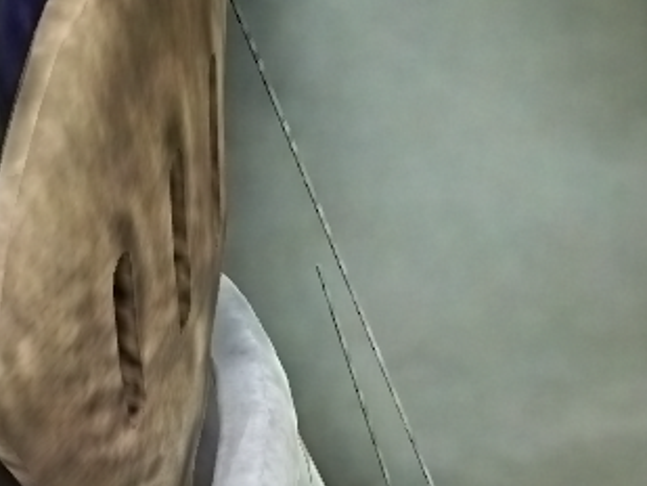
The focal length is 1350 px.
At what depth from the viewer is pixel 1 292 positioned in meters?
0.116

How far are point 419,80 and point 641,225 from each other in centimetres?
5.2

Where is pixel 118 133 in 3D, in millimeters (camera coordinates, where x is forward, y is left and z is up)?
(123, 18, 10)

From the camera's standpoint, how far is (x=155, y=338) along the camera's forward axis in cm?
15.9

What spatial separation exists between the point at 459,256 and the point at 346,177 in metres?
0.028

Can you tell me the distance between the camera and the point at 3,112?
23.3 centimetres

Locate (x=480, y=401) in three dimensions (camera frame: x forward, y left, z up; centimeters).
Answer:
(29.4, -3.4, -3.4)

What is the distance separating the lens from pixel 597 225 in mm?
250

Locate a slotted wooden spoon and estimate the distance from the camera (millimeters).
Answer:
(74, 179), 118 millimeters

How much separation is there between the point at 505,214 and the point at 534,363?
0.044 metres

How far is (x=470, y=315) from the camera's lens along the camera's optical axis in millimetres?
274

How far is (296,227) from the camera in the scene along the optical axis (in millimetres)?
265

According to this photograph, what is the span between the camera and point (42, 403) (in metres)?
0.134

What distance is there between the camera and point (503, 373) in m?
0.286
